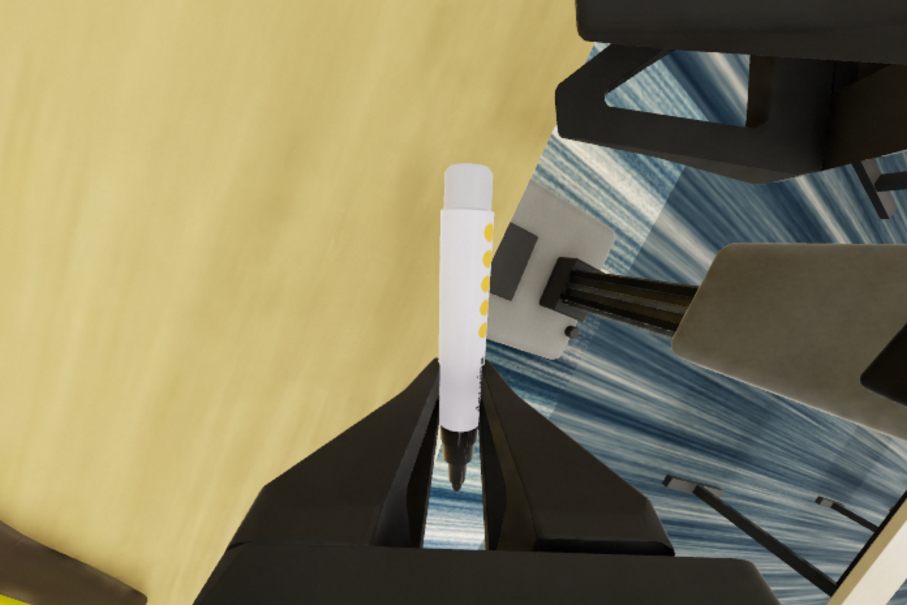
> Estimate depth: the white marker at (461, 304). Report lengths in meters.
0.094 meters.
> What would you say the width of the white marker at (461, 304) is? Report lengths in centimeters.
1.6 centimeters.
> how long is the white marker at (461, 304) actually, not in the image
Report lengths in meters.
0.116 meters.
